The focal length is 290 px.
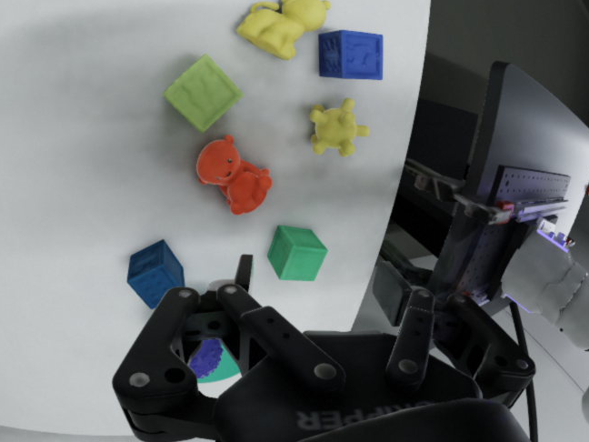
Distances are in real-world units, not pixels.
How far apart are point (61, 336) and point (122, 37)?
45.9 centimetres

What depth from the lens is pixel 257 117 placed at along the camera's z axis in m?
0.316

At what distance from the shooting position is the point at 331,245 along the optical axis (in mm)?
453

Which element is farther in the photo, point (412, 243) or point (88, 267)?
point (412, 243)

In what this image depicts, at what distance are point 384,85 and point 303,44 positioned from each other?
0.129 m

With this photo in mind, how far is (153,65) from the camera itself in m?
0.244

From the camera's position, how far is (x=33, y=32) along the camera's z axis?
0.542 ft

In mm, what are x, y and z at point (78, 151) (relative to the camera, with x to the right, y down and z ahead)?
(-236, -78, 251)

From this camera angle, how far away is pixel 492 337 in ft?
0.294

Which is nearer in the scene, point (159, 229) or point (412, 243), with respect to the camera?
point (159, 229)

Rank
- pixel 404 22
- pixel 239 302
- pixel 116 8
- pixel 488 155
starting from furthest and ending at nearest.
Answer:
pixel 488 155, pixel 404 22, pixel 116 8, pixel 239 302

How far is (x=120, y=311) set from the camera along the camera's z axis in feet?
1.207

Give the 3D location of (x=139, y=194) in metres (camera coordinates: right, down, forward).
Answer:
(-0.180, -0.032, 0.304)

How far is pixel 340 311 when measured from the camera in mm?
552

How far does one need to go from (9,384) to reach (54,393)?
0.123 meters

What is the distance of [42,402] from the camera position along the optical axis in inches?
15.61

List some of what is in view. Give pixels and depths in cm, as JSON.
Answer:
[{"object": "dark blue block", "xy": [156, 271], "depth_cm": 30.1}, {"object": "yellow toy", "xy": [295, 20], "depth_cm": 24.4}, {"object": "red orange toy animal", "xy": [220, 155], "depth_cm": 28.6}, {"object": "light green block", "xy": [202, 92], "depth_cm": 23.2}]

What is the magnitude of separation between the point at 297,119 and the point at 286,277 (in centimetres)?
20.1
